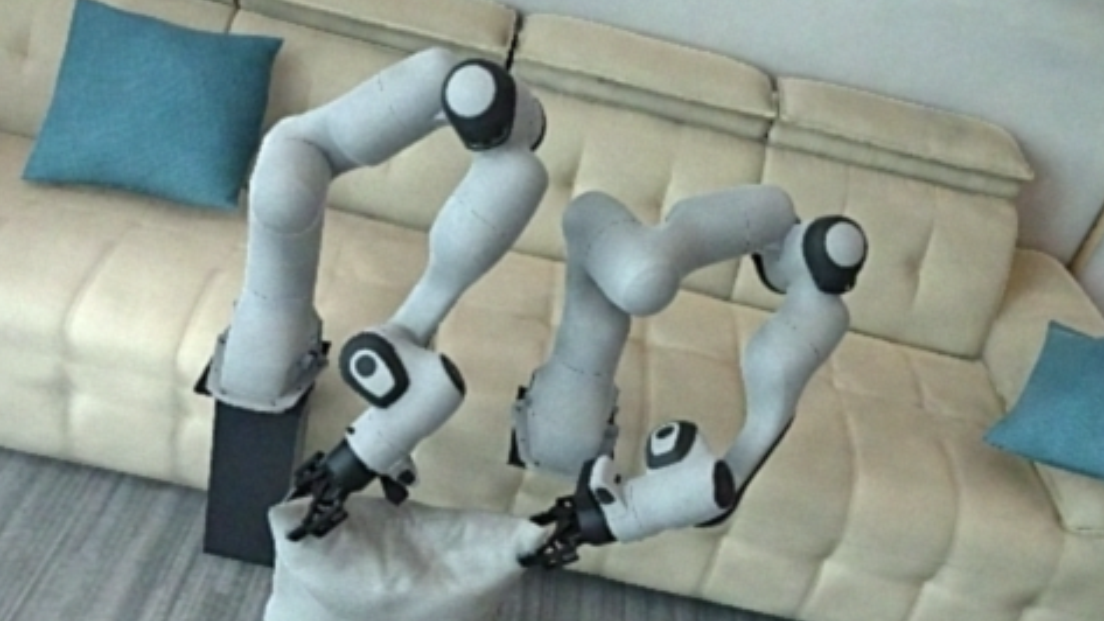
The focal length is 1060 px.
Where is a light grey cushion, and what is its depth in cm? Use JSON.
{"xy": [390, 561], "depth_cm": 160.0}
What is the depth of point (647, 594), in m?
2.104
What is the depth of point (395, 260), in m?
2.166
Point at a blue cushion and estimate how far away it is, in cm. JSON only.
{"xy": [197, 134], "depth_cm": 205.0}
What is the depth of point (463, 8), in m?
2.333
